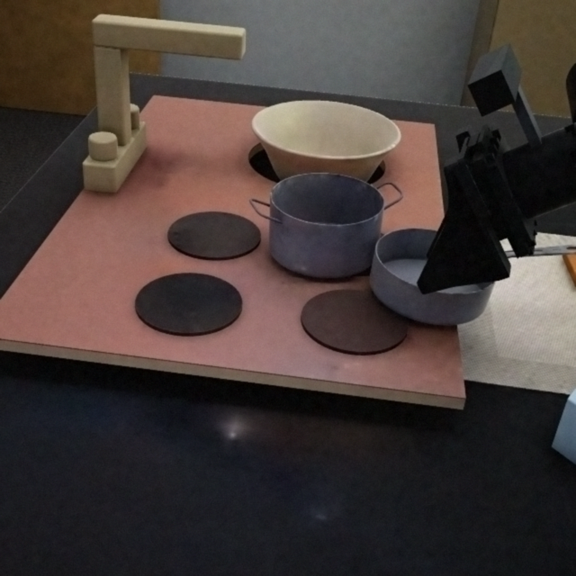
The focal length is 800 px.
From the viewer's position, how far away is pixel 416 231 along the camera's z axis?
806 mm

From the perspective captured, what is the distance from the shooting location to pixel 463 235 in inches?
24.88

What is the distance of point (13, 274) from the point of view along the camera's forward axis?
837 millimetres

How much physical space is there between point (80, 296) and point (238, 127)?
17.66 inches

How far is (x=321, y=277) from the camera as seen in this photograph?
0.784 m

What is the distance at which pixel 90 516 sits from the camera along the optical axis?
1.901ft

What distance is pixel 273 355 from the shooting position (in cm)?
68.3

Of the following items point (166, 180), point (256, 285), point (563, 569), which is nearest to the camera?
point (563, 569)

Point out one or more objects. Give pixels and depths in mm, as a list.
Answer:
- pink play kitchen board [140, 237]: 836 mm
- beige sink bowl [289, 153]: 932 mm
- grey deep pot [315, 210]: 866 mm

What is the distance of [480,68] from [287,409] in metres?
0.317

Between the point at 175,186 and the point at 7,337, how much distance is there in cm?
32.3

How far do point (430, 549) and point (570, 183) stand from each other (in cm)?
28.6

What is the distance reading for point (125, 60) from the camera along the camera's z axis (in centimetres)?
89.8

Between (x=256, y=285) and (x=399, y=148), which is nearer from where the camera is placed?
(x=256, y=285)

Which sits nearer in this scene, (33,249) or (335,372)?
(335,372)

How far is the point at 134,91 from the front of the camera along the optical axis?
1.313 metres

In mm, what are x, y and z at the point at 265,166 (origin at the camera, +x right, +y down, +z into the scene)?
(-30, -168, 1103)

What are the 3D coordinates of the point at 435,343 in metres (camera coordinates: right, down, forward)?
(0.131, 0.049, 0.713)
